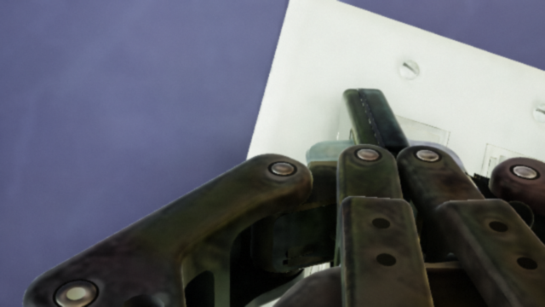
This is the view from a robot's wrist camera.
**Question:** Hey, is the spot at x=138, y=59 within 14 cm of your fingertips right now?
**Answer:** yes

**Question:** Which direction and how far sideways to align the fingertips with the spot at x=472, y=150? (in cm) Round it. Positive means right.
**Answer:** 4

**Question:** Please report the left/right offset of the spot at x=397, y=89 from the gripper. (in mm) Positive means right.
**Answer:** 14

